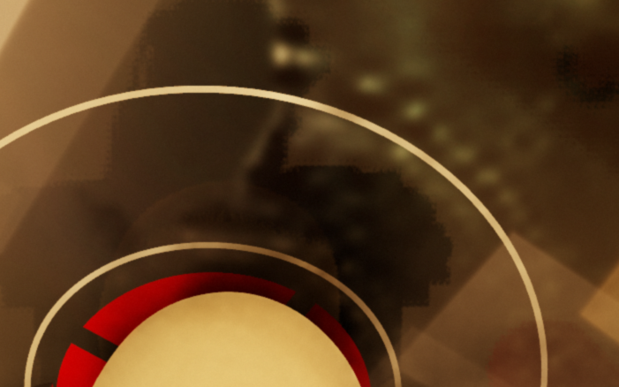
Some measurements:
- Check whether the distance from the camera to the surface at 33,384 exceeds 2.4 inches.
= yes
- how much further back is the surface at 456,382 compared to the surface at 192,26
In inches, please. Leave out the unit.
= 1
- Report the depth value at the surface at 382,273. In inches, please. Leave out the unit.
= 6
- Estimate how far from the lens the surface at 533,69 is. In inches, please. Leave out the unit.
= 5
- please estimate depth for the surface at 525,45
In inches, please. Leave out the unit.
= 5
